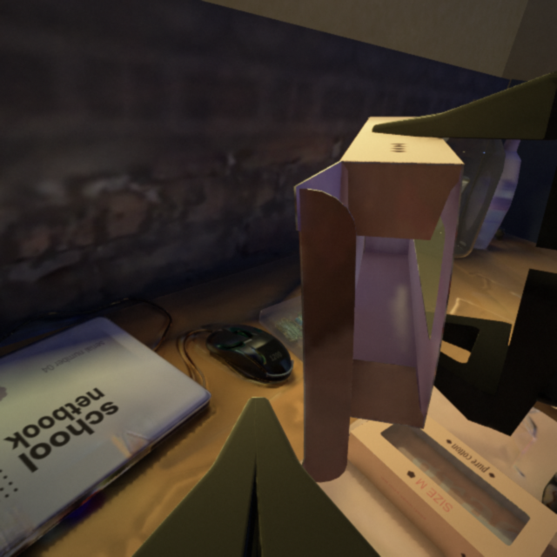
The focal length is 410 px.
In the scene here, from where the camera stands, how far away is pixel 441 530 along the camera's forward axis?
0.36 meters

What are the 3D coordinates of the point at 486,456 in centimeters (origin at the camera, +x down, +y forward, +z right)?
(20.0, 46.5, 23.4)

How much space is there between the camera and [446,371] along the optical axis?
0.19 metres

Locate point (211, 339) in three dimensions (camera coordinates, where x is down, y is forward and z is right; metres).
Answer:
(0.081, 0.547, -0.088)

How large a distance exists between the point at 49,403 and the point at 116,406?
0.06m

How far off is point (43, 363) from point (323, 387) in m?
0.44

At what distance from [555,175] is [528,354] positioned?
7.6cm

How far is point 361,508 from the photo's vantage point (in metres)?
0.39

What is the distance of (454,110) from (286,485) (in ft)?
0.48

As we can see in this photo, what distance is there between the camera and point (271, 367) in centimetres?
51.9

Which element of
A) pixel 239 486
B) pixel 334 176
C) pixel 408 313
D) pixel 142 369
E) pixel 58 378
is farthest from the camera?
pixel 142 369

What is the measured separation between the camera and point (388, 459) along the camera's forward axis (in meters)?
0.40

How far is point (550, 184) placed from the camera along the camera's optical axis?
142.2cm

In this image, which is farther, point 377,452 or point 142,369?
point 142,369

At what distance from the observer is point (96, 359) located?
1.568ft

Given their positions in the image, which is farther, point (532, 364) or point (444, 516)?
point (444, 516)

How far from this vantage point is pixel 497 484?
0.40 m
